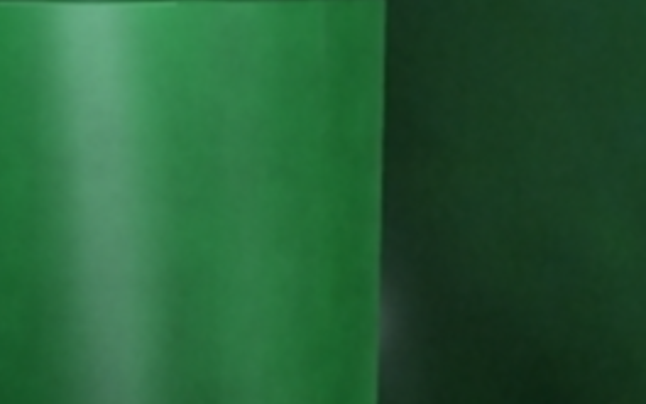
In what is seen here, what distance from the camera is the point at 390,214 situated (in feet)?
0.490

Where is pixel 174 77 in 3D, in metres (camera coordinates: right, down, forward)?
(-0.010, -0.009, 0.098)

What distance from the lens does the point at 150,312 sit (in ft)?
0.330

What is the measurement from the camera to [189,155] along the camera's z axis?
0.100m

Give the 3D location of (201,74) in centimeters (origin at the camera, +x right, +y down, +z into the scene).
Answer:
(-0.8, -0.9, 9.9)

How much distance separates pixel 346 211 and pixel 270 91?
0.014 m

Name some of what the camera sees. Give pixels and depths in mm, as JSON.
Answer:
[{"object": "teacup", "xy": [25, 224], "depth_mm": 99}]

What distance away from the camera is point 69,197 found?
0.099 m

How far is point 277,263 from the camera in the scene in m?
0.105

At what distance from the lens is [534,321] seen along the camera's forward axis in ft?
0.501

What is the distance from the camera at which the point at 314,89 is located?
0.105m

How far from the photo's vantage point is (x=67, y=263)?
0.099 metres
